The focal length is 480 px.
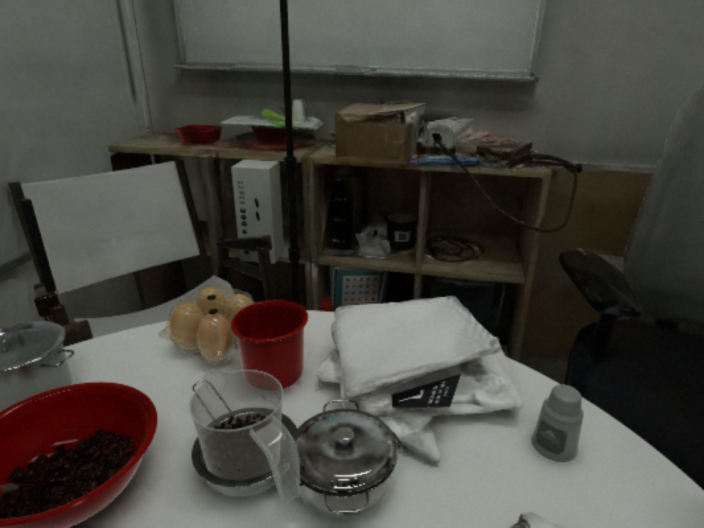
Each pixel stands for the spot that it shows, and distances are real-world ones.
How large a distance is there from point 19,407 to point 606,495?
568 mm

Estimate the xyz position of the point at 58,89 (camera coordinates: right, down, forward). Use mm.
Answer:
(-835, -499, 1394)

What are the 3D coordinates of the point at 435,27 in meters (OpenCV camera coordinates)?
(0.263, -0.746, 1.494)

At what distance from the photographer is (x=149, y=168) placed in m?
1.457

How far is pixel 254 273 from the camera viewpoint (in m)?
1.369

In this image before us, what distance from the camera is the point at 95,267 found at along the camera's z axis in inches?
54.13

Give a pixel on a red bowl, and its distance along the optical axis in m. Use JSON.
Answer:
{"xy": [9, 436], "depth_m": 0.464}

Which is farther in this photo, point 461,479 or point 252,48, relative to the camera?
point 252,48

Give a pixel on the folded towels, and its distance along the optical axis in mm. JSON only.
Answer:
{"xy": [373, 358], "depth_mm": 539}

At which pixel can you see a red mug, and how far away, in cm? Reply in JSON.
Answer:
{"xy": [278, 346], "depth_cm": 54.5}

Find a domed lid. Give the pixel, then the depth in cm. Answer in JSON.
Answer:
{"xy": [350, 442], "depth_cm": 43.5}

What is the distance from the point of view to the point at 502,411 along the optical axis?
547mm

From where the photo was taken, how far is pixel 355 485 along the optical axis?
15.74 inches

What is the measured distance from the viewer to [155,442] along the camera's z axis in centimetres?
50.4

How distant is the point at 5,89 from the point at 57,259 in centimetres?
44.2

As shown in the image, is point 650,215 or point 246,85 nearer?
point 650,215

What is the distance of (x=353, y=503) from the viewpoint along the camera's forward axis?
0.412m

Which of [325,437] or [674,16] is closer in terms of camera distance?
[325,437]

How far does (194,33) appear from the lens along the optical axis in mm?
1659

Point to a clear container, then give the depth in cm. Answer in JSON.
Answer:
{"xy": [217, 404], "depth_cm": 47.4}

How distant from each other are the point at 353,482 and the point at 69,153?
1443mm

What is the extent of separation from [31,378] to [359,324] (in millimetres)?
365
